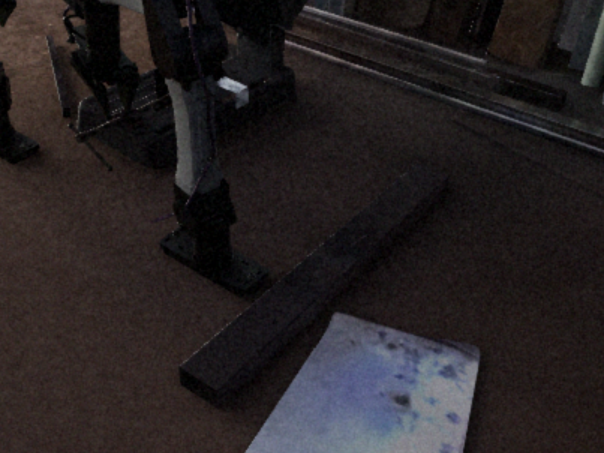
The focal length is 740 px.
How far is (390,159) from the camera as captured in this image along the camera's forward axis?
1547 mm

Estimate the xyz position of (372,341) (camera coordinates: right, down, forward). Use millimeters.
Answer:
(108, 175, 1125)

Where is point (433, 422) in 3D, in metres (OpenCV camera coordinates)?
(0.181, 0.268, 1.009)

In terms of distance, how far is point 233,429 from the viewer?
3.286 feet

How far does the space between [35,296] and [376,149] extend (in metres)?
0.760

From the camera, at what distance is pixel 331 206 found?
1.413 metres

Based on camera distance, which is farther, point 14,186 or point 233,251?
point 14,186

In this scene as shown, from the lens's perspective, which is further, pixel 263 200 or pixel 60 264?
pixel 263 200

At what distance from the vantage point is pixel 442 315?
1186mm

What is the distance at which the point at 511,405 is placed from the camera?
1046 mm

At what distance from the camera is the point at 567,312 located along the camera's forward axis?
119.8 cm

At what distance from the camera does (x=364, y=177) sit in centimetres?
149.2

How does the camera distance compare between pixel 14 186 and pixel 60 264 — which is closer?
pixel 60 264

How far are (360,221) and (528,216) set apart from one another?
1.106 ft

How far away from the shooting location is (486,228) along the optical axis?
1.369 meters

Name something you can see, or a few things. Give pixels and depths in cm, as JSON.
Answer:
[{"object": "dark steel beam", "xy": [420, 185], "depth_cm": 140.5}, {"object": "long square tube", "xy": [543, 95], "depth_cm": 172.7}]

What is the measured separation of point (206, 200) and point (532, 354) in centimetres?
55.7

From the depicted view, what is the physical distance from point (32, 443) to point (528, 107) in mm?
1237
